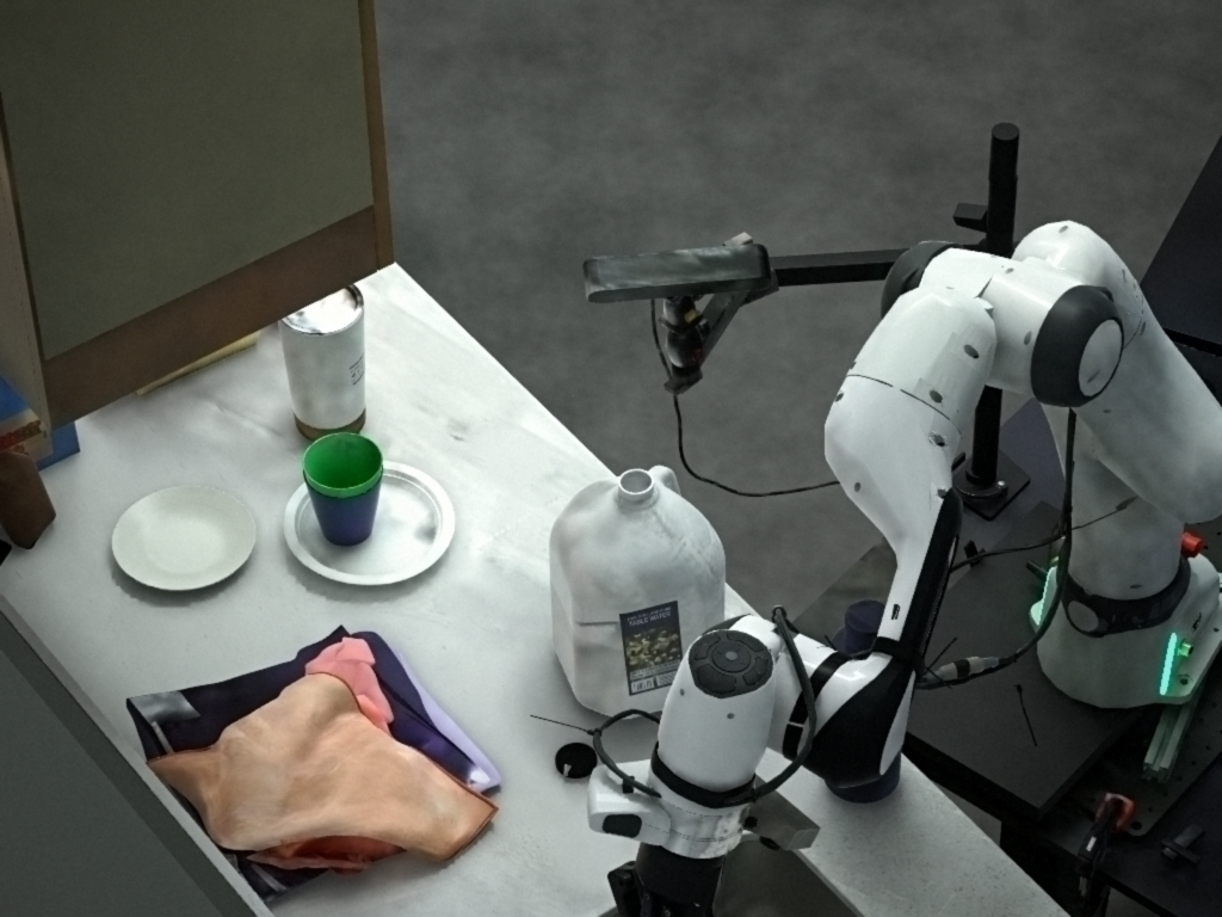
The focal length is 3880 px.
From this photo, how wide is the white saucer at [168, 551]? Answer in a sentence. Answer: To fit around the white saucer at [168, 551], the fingers should spread 0.5 ft.
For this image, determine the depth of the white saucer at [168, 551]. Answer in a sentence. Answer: From where the picture was taken, the white saucer at [168, 551] is about 12.7 ft away.
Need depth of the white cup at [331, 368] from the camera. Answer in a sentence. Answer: The picture puts the white cup at [331, 368] at a depth of 12.7 ft.
